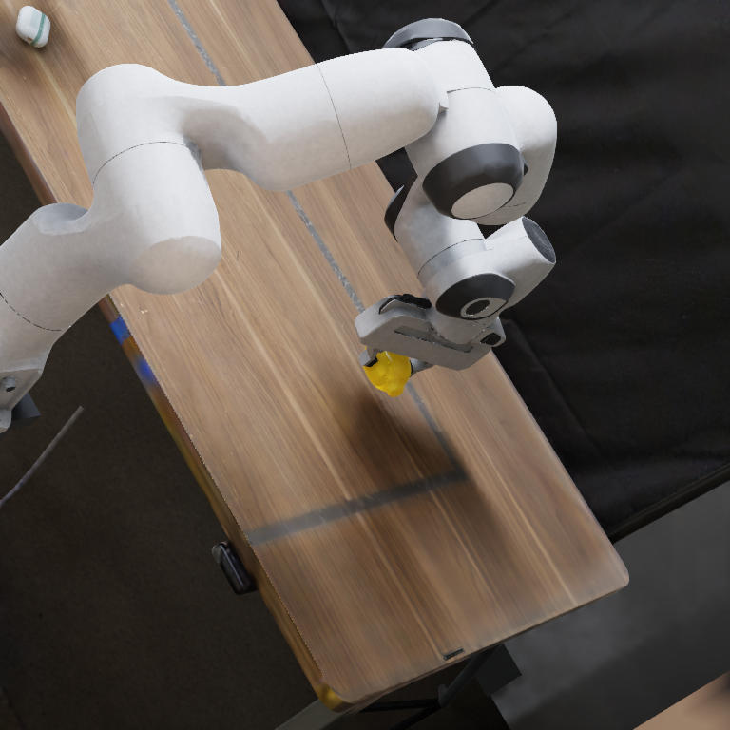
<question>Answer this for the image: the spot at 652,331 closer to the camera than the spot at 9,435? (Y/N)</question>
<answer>Y</answer>
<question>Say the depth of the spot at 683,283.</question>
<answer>roughly 2.8 metres</answer>
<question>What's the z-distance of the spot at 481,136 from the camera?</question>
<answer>roughly 2.0 metres</answer>
